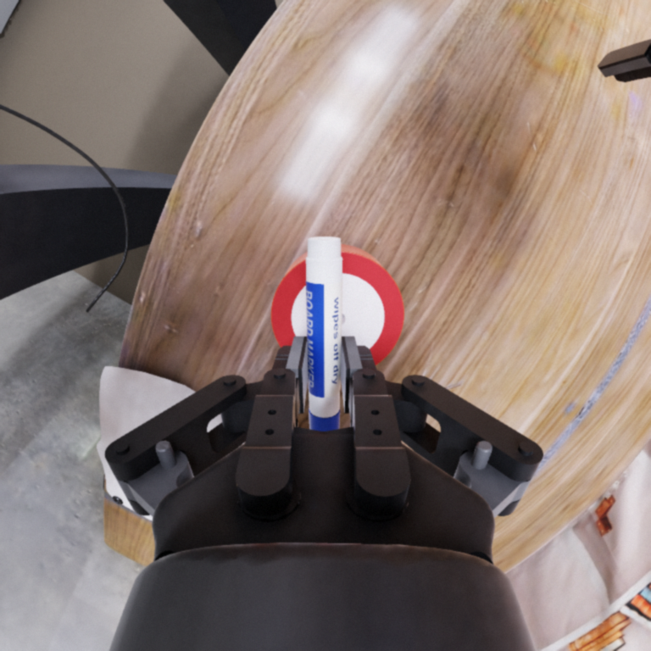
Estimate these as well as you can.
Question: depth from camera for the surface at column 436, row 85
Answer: From the viewpoint of this photo, the surface at column 436, row 85 is 0.178 m away.

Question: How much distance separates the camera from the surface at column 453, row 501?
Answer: From the viewpoint of this photo, the surface at column 453, row 501 is 0.064 m away.

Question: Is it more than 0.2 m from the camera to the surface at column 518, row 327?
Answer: yep

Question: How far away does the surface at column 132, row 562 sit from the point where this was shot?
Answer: Relative to the camera, the surface at column 132, row 562 sits at a depth of 0.425 m.

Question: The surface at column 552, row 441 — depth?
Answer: From the viewpoint of this photo, the surface at column 552, row 441 is 0.300 m away.

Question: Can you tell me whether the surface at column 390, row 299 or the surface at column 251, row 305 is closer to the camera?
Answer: Of the two, the surface at column 390, row 299 and the surface at column 251, row 305, the one nearest the camera is the surface at column 390, row 299.

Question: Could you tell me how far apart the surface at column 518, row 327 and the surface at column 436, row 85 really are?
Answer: The distance separating the surface at column 518, row 327 and the surface at column 436, row 85 is roughly 0.209 m.

